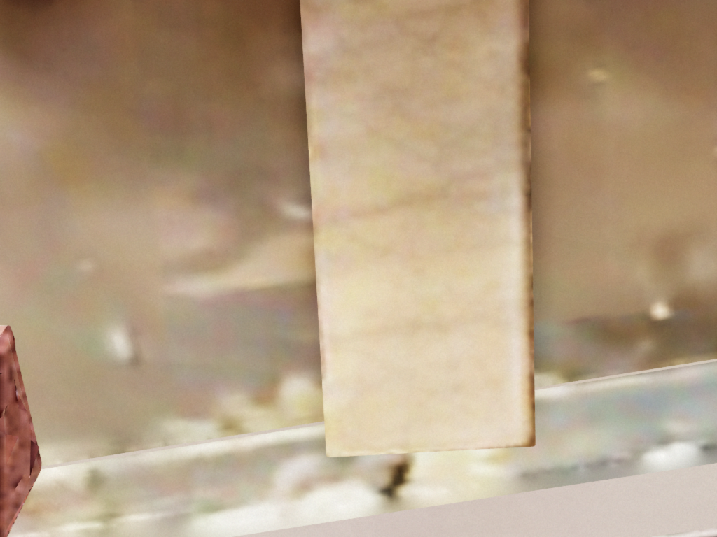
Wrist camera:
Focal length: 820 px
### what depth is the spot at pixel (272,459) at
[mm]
242 mm

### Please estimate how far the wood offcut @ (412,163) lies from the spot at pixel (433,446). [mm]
74 mm

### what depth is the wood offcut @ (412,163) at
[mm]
196 mm

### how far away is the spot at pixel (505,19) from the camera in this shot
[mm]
188 mm

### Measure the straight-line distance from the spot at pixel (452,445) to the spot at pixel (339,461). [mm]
42 mm

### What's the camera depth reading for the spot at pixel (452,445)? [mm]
213 mm

